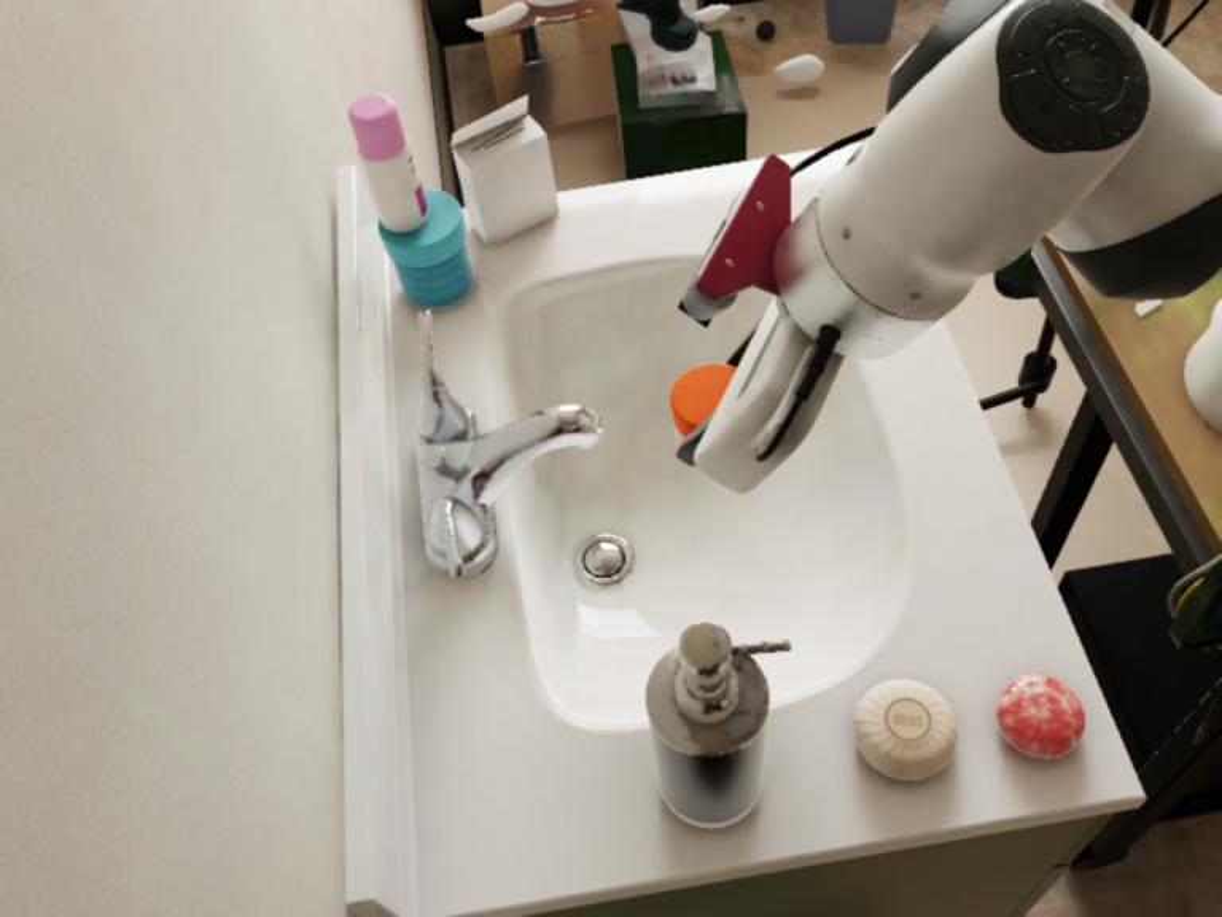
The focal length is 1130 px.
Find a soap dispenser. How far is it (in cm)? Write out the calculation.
Location: (716, 763)
Edge pixels: (650, 733), (766, 743)
Span in pixels = √((766 − 650)² + (743 − 733)²) = 116 px
Actual span ≈ 6.5 cm
Depth = focal length × actual span / span in pixels = 1130 × 6.5 / 116 = 63.3 cm
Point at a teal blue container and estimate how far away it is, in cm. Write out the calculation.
Location: (443, 285)
Edge pixels: (401, 288), (474, 267)
Span in pixels = √((474 − 401)² + (288 − 267)²) = 76 px
Actual span ≈ 6.3 cm
Depth = focal length × actual span / span in pixels = 1130 × 6.3 / 76 = 93.7 cm
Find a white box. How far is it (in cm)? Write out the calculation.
Location: (511, 153)
Edge pixels: (463, 192), (548, 151)
Span in pixels = √((548 − 463)² + (192 − 151)²) = 94 px
Actual span ≈ 8.2 cm
Depth = focal length × actual span / span in pixels = 1130 × 8.2 / 94 = 98.6 cm
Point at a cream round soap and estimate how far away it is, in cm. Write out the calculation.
Location: (918, 733)
Edge pixels: (852, 729), (957, 729)
Span in pixels = 957 − 852 = 105 px
Actual span ≈ 6.3 cm
Depth = focal length × actual span / span in pixels = 1130 × 6.3 / 105 = 67.8 cm
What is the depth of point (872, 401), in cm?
86.5
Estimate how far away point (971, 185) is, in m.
0.461
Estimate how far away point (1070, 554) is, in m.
1.747
